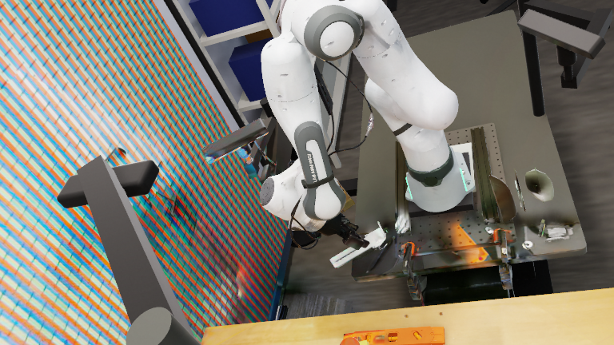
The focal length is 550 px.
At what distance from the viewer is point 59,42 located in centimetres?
148.0

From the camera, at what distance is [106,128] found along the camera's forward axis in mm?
1594

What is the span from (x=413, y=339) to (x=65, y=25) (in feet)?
4.038

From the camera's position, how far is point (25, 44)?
4.496ft

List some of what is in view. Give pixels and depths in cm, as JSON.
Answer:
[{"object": "white bracket", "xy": [376, 237], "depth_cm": 153.6}, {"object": "brown curved shell", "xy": [504, 209], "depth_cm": 136.2}]

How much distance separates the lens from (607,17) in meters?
1.186

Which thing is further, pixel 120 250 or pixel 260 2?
pixel 260 2

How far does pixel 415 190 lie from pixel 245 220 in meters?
1.009

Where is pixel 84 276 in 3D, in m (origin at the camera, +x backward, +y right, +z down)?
(-1.414, -0.576, 0.270)

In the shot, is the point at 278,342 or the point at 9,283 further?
the point at 278,342

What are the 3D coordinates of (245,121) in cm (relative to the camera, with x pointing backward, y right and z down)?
(-296.8, -33.6, -27.6)

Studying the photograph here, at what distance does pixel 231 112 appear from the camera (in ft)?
7.633

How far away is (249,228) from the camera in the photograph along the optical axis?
91.48 inches

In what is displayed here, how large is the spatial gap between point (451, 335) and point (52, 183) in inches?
40.43

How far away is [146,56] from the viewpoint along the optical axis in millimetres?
1837

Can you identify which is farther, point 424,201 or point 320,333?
point 424,201

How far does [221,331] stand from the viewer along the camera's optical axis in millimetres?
1456

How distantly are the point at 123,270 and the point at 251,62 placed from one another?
238.7cm
